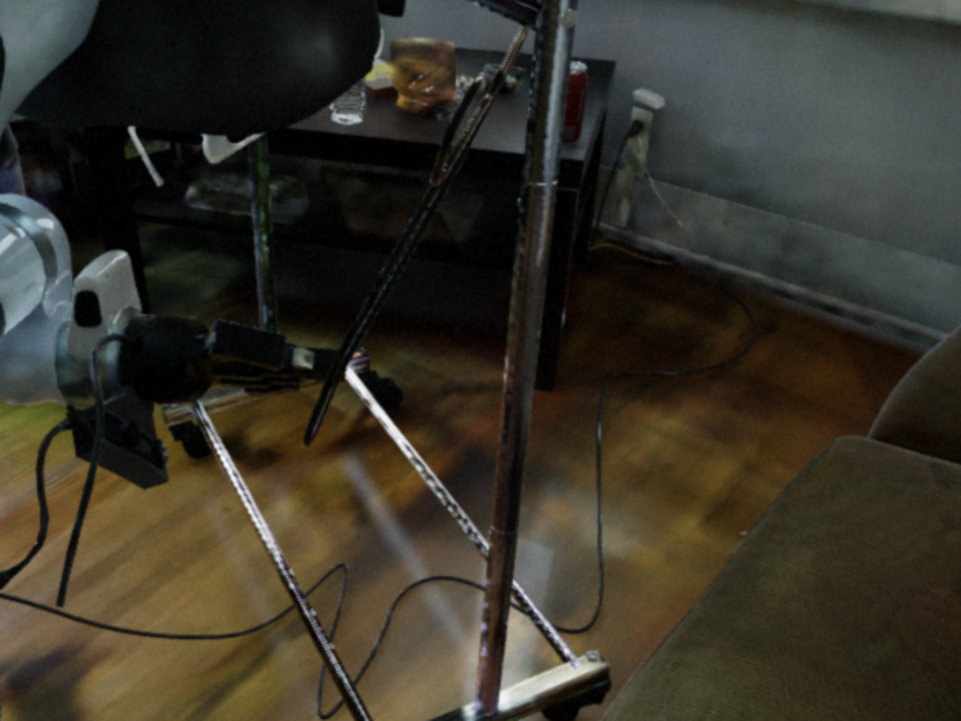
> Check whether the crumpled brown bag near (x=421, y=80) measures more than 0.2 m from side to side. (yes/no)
no
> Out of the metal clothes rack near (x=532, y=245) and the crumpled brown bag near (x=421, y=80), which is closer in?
the metal clothes rack
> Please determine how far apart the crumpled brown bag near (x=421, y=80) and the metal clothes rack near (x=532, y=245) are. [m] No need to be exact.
1.01 m
